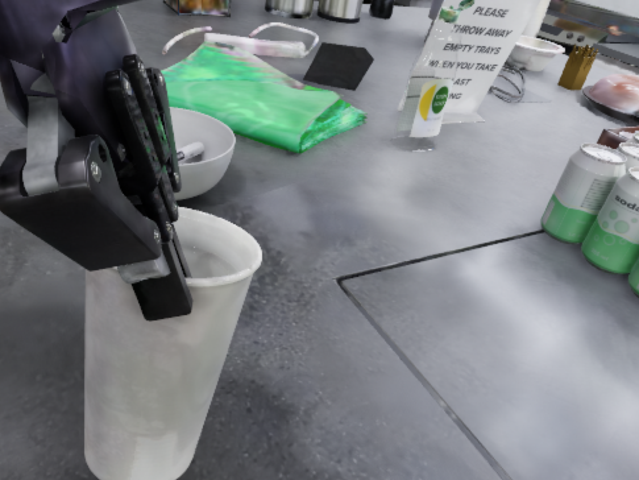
How far apart are pixel (426, 406) and the green folded cloth at pixel (220, 67) in real space, point to point in centimeters?
~74.6 centimeters
Could you estimate how far the green folded cloth at pixel (220, 67) is from the camera in centimeters?
~96.0 centimeters
Is pixel (225, 106) or is pixel (610, 342) the farther one from the camera?
Pixel (225, 106)
Taking 300 centimeters as the threshold, is pixel (413, 17) beyond it from the camera?
No
Estimate the camera's range to pixel (551, 396). (Unit: centimeters)
~46.7 centimeters
For this image, determine the depth of pixel (426, 406). (Unit: centimeters)
~43.3 centimeters
From where the camera stands, is pixel (38, 277) or pixel (390, 280) closer?
Pixel (38, 277)
